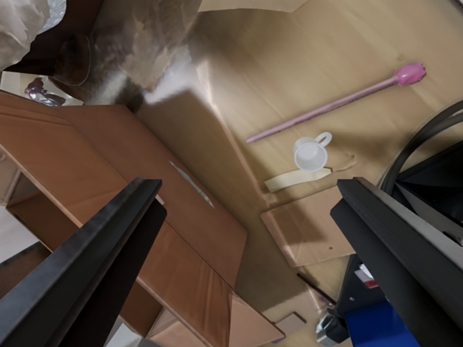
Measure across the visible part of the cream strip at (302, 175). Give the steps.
Real size ≈ 8.6 cm
Opposite edges: (266, 186), (328, 168)
Size in pixels = √((328 - 266)² + (186 - 168)²) = 65 px
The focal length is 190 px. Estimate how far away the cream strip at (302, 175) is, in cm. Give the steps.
Depth = focal length × real size / size in pixels = 190 × 8.6 / 65 = 25.1 cm
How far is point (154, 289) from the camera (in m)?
0.130
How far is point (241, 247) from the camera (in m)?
0.271
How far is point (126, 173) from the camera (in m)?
0.214
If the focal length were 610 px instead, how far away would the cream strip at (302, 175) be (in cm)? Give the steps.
Depth = focal length × real size / size in pixels = 610 × 8.6 / 65 = 80.7 cm
